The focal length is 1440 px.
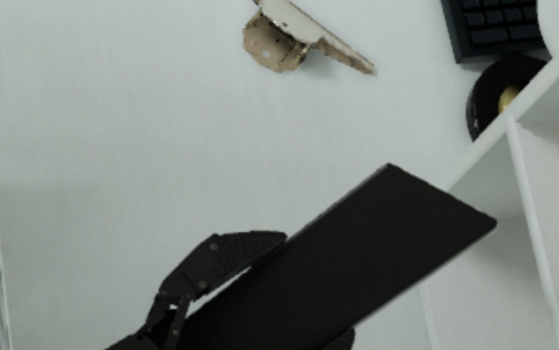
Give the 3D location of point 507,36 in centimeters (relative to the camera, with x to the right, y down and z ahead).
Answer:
(22.1, -13.4, 139.1)

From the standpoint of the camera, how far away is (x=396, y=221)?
0.98 metres

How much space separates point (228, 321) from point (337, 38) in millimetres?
451

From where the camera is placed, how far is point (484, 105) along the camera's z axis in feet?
4.47

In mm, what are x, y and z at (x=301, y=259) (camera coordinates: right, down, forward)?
(15, 58, 989)

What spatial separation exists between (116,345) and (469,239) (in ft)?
0.81

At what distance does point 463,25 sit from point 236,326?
0.52 m

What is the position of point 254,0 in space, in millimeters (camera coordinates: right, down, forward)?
(-24, -164, 1363)

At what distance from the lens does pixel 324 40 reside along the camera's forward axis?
53.13 inches

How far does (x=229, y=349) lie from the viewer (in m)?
0.99

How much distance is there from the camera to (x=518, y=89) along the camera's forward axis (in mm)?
1364

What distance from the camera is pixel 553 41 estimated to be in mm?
1164

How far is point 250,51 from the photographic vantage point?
1.34 meters

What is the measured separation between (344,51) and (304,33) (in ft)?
0.15

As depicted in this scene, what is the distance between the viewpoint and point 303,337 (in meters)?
0.98

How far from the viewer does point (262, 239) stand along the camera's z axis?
0.98 m
